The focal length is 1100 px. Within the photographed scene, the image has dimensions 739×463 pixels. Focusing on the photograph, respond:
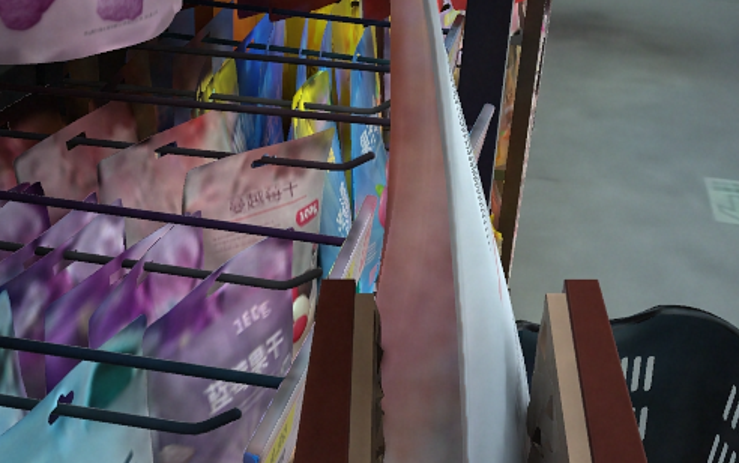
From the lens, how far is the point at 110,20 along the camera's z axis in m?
0.530

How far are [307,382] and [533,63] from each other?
6.217 feet

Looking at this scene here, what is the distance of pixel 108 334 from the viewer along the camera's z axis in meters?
0.554

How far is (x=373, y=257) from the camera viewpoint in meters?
0.959

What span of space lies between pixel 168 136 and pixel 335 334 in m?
0.630

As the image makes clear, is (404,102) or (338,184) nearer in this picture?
(404,102)

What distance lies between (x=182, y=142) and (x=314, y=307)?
0.154 meters

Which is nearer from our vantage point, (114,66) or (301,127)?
(301,127)

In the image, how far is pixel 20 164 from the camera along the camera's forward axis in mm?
685

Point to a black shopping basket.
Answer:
(685,390)

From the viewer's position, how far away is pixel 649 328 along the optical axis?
56.79 inches

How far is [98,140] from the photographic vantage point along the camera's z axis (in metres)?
0.731

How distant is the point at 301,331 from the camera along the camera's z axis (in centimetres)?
76.8

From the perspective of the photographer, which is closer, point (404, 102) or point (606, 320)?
point (606, 320)

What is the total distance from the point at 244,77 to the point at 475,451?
2.855ft

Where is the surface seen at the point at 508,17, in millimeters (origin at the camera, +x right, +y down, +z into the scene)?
(91, -141, 722)

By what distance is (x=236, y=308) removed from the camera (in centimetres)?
59.9

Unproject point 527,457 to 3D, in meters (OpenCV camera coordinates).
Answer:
(0.018, 0.025, 0.123)
